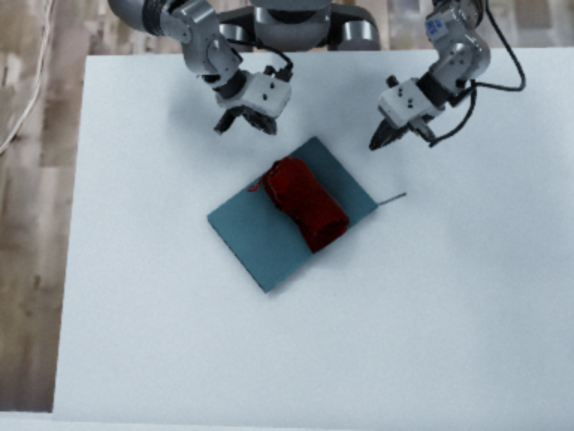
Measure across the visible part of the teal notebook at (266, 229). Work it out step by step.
Real span ≈ 15.1 cm
Edges: (237, 192), (298, 269)
Apparent span = √((298 − 237)² + (269 − 192)²) = 98 px
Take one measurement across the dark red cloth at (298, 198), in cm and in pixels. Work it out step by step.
Real span ≈ 14.2 cm
Edges: (269, 170), (339, 237)
Apparent span = √((339 − 269)² + (237 − 170)²) = 97 px
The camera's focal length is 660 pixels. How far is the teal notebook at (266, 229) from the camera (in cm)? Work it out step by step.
Depth = focal length × real span ÷ apparent span = 660 × 15.1 ÷ 98 = 101.7 cm
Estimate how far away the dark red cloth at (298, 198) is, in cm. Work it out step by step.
Depth = focal length × real span ÷ apparent span = 660 × 14.2 ÷ 97 = 96.6 cm
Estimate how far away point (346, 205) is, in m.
1.01
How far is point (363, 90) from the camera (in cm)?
107.9
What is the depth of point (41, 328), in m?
1.76
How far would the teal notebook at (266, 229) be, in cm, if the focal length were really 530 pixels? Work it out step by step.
Depth = focal length × real span ÷ apparent span = 530 × 15.1 ÷ 98 = 81.7 cm
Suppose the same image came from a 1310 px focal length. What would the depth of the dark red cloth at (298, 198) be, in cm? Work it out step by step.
Depth = focal length × real span ÷ apparent span = 1310 × 14.2 ÷ 97 = 191.8 cm
